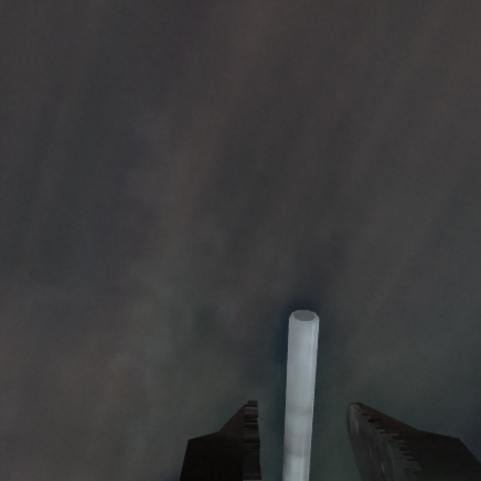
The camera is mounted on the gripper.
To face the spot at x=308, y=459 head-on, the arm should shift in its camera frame down.
